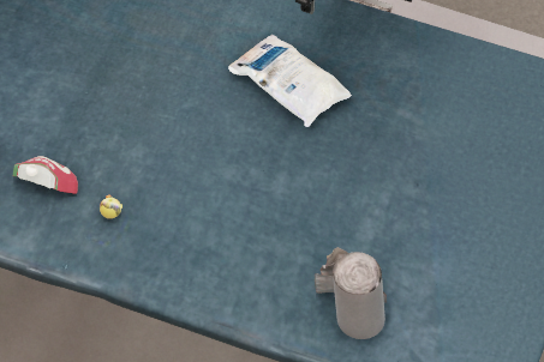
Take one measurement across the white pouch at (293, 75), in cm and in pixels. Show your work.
Real span: about 9.4 cm
Opposite edges: (276, 99), (307, 57)
Apparent span = sqrt((307 - 276)^2 + (99 - 57)^2) = 52 px
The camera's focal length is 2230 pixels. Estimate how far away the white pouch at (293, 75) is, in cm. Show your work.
Distance from the camera = focal length * real span / apparent span = 2230 * 9.4 / 52 = 403.1 cm
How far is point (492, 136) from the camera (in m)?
3.830
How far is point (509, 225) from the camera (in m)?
3.718
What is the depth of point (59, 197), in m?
3.717
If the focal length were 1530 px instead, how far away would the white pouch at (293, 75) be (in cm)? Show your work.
Distance from the camera = focal length * real span / apparent span = 1530 * 9.4 / 52 = 276.6 cm
